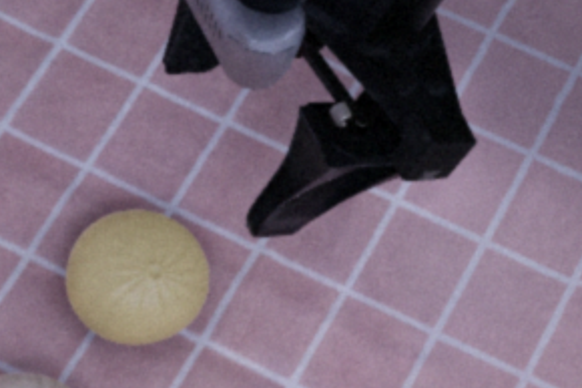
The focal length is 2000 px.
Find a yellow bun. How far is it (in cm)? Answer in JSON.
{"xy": [121, 290], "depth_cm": 74.6}
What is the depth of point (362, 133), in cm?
63.1
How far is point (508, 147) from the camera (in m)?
0.82
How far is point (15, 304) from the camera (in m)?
0.78
